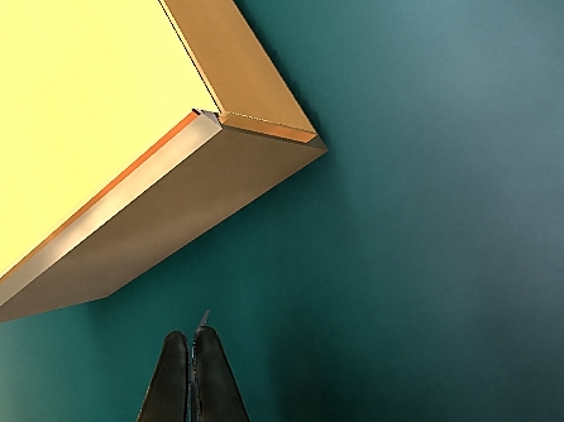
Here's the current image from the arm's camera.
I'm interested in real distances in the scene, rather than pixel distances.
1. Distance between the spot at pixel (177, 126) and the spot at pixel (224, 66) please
1.8 cm
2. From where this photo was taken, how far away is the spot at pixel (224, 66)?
9.7 cm
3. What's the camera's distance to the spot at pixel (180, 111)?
8.8 cm
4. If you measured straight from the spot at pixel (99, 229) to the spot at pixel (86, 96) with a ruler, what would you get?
3.2 cm
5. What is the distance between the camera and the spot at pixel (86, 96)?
10.0 cm
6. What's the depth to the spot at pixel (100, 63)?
9.8 cm
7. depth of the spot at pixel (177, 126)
9.0 cm
